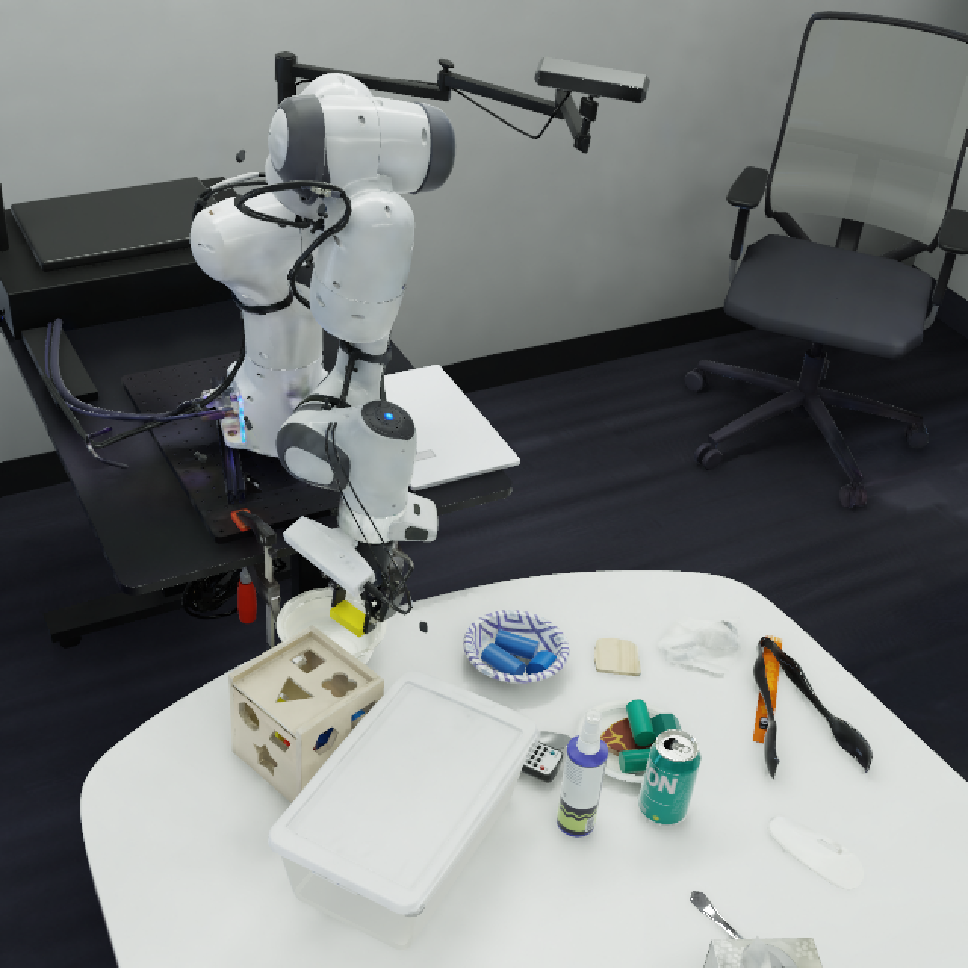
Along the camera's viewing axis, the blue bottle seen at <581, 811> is 1.8 m out.
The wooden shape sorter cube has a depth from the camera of 1.8 m.
